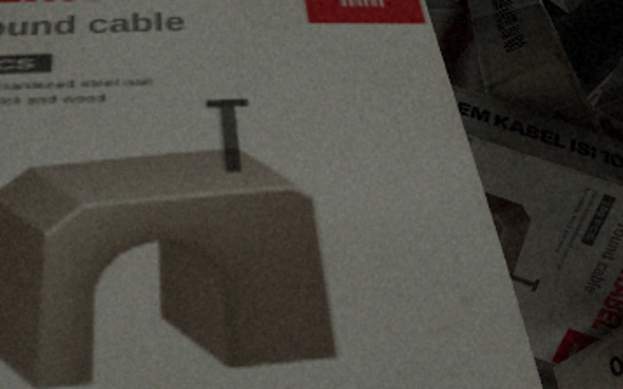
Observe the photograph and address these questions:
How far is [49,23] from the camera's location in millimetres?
140

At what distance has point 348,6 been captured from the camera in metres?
0.146

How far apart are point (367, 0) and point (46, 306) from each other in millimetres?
58

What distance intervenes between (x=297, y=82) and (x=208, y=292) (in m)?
0.032

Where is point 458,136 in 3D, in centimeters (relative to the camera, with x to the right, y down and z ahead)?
(1.5, -0.6, 13.2)

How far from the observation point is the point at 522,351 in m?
0.112

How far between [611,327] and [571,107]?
6.6 centimetres

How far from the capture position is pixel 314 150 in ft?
0.420

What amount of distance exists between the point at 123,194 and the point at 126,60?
0.069ft

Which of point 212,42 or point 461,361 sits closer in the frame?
point 461,361

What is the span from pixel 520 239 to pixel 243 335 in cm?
26.0

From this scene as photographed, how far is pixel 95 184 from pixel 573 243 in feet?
0.842

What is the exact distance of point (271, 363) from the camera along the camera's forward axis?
0.356 feet

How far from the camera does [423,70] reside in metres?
0.139

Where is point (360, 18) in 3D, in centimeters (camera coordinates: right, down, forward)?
(0.6, -2.1, 14.5)

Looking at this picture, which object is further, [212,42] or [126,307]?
[212,42]

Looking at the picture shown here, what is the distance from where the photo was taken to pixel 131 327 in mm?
110

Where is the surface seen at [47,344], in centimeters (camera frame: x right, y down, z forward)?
(-2.3, 1.3, 10.8)

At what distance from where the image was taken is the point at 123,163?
124 millimetres

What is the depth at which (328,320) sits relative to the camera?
11.3cm
